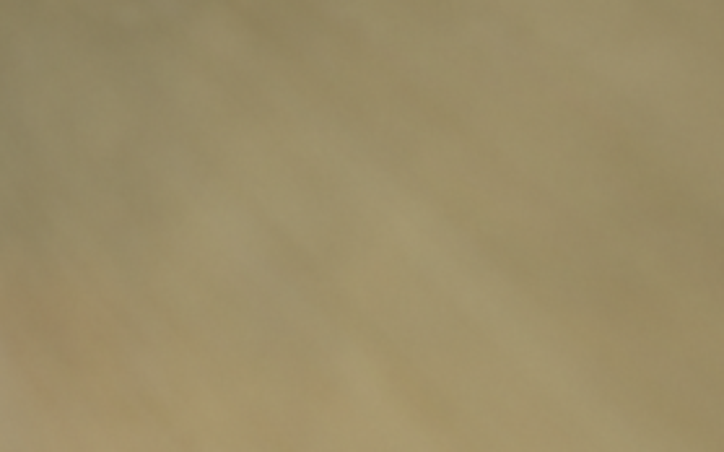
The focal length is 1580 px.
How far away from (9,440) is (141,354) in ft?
0.07

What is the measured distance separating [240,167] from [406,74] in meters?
0.02

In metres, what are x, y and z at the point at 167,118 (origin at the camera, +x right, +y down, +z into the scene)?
(-0.015, -0.008, 0.121)

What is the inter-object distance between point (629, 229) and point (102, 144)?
0.174 feet

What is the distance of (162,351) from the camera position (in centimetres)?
12.1

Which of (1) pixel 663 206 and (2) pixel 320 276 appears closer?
(1) pixel 663 206

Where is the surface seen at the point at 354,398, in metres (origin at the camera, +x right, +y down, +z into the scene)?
(-0.001, 0.011, 0.105)

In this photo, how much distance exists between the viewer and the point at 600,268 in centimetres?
9.0

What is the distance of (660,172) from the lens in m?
0.09

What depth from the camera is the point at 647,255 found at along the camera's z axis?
88mm

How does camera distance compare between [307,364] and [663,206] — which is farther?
[307,364]

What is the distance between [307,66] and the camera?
0.11 m

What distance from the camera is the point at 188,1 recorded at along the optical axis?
11.9cm

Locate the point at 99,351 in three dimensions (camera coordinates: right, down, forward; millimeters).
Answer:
(-21, 10, 127)

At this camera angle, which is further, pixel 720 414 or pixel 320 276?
pixel 320 276

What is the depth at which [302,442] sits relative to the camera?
109 millimetres

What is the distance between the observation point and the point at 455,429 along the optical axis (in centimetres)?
9.8

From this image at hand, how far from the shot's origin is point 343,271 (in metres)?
0.11

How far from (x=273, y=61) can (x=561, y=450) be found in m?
0.04
